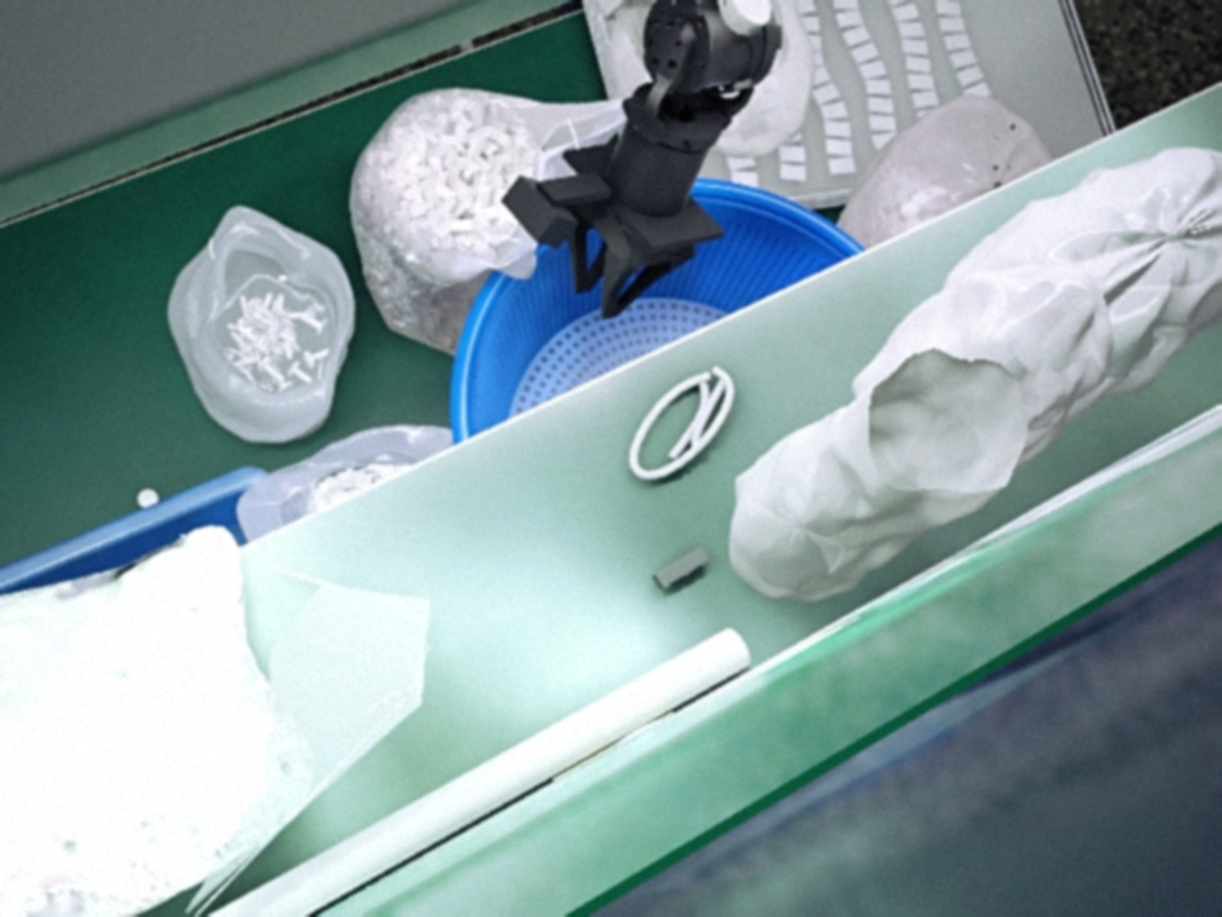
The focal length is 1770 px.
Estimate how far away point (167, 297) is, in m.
1.461
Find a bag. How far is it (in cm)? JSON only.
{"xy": [856, 520], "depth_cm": 94.3}
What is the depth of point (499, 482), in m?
1.077
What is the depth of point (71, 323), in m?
1.435
